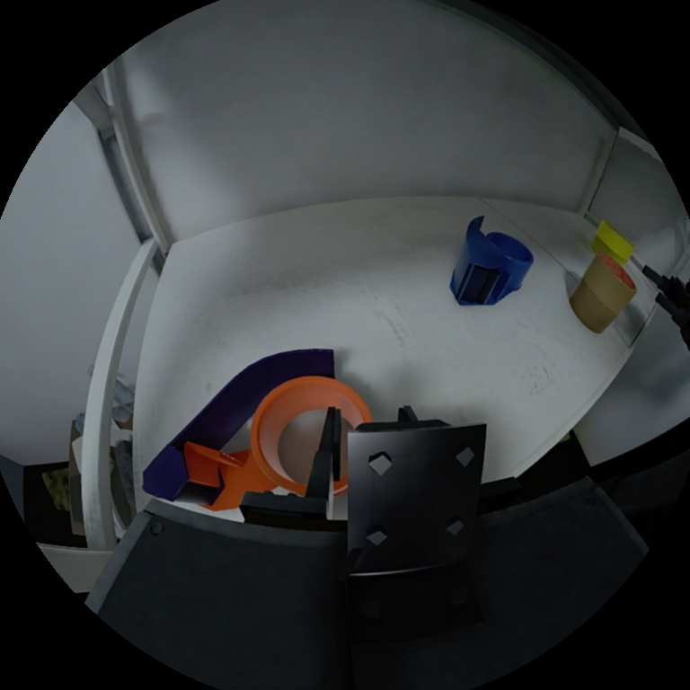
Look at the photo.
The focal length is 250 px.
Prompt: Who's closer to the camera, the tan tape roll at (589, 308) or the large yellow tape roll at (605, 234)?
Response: tan tape roll

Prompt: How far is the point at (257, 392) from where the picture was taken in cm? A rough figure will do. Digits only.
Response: 18

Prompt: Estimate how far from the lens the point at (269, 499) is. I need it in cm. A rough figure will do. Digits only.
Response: 6

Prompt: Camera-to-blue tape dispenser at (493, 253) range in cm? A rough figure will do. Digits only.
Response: 23

